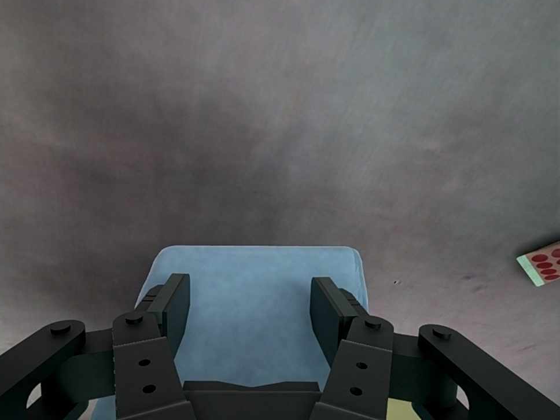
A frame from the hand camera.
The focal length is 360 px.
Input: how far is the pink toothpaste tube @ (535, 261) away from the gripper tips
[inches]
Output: 9.6 inches
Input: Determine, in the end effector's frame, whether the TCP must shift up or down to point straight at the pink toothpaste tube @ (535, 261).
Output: down
